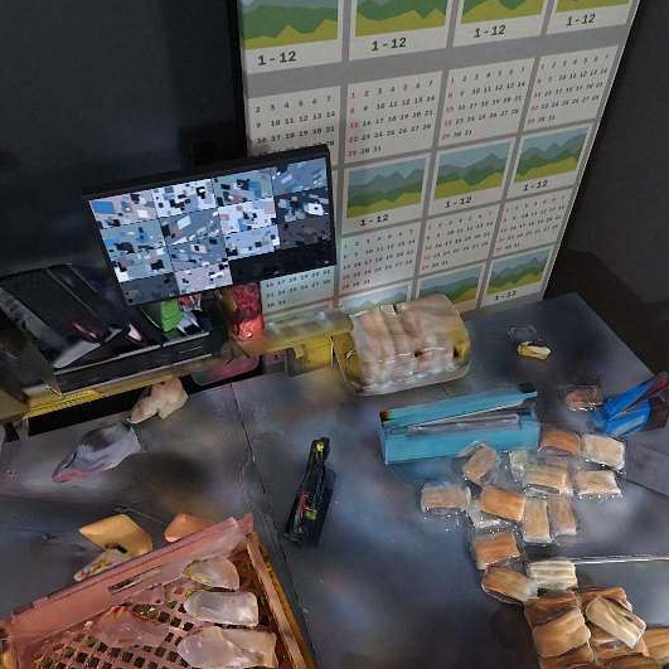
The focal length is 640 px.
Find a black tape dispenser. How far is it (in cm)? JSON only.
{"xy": [309, 519], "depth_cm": 148.3}
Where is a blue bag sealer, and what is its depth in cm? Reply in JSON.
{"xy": [431, 435], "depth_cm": 166.6}
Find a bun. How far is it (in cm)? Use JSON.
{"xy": [549, 644], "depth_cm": 127.7}
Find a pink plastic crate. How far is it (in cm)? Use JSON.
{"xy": [44, 631], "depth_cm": 121.6}
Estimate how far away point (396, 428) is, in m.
1.642
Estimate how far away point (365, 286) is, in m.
1.839
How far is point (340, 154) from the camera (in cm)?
151.9
